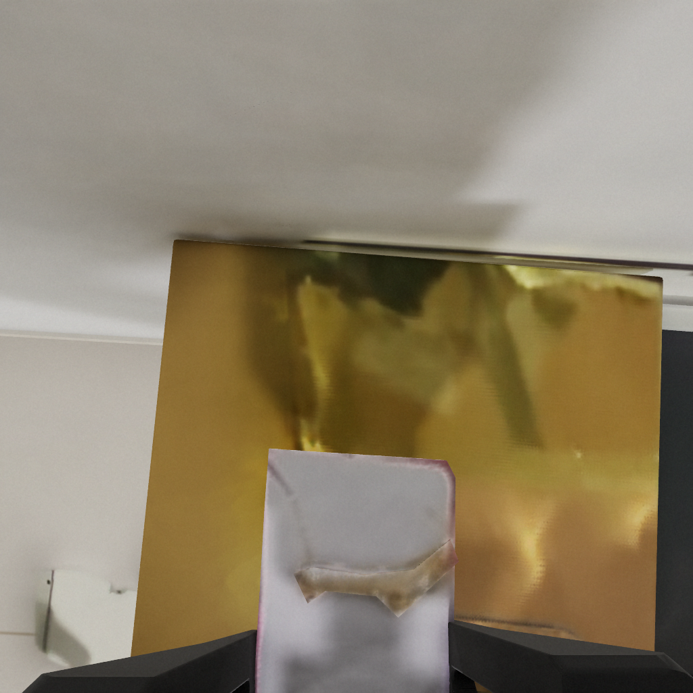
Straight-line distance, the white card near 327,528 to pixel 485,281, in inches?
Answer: ~5.4 inches
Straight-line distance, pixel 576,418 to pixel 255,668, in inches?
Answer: ~6.4 inches
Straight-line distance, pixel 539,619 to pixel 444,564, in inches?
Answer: ~4.7 inches
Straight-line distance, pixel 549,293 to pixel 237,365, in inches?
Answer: ~5.7 inches
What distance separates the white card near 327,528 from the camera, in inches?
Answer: ~5.1 inches
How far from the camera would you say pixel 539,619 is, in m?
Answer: ~0.209 metres
